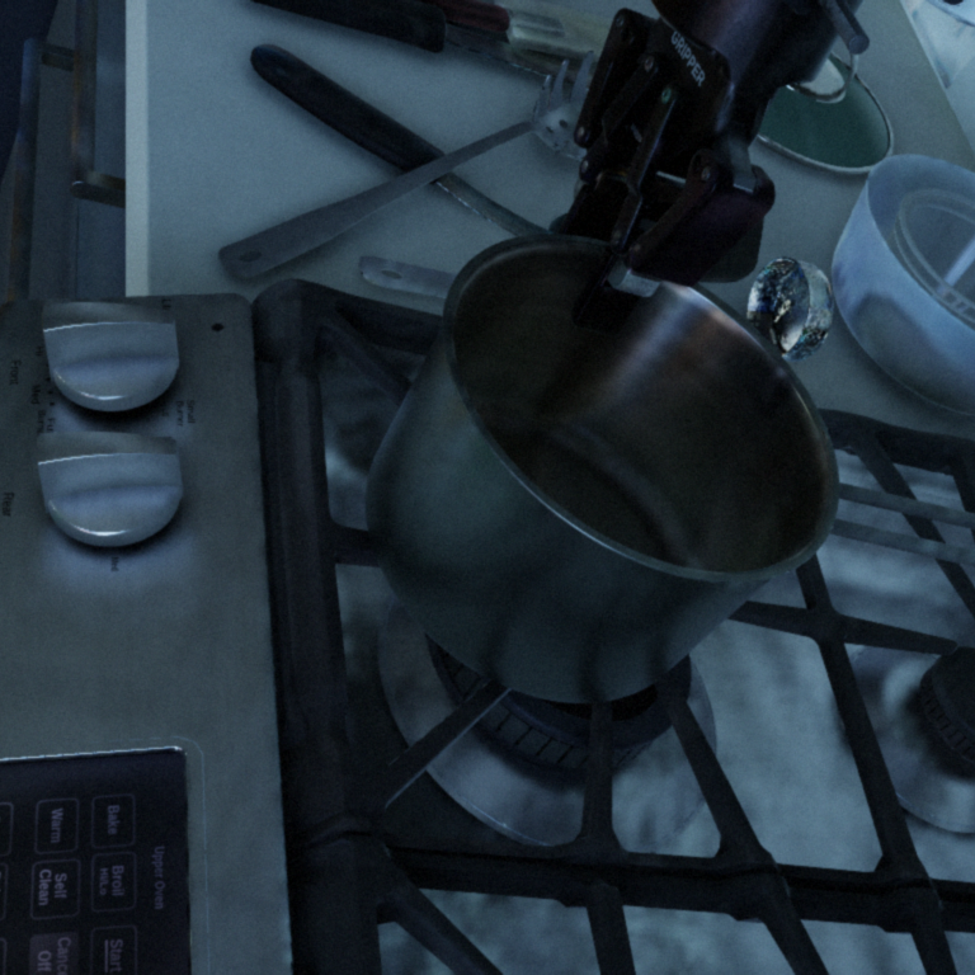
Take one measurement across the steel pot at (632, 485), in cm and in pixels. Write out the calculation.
True size ≈ 14.6 cm
Edge pixels: (617, 699), (811, 397)
Size in the image = √((811 − 617)² + (699 − 397)²) = 359 px
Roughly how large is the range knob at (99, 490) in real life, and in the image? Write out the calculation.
True size ≈ 5.3 cm
Edge pixels: (41, 490), (182, 490)
Size in the image = 182 − 41 = 141 px
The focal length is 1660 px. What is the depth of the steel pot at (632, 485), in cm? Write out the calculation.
Depth = focal length × true size ÷ size in the image = 1660 × 14.6 ÷ 359 = 67.5 cm
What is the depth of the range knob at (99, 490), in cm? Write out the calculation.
Depth = focal length × true size ÷ size in the image = 1660 × 5.3 ÷ 141 = 62.4 cm
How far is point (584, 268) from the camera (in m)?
0.686
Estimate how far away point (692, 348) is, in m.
0.705
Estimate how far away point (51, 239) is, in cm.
117.2
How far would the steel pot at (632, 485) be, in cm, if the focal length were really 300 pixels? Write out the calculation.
Depth = focal length × true size ÷ size in the image = 300 × 14.6 ÷ 359 = 12.2 cm
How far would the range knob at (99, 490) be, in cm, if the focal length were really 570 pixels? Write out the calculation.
Depth = focal length × true size ÷ size in the image = 570 × 5.3 ÷ 141 = 21.4 cm
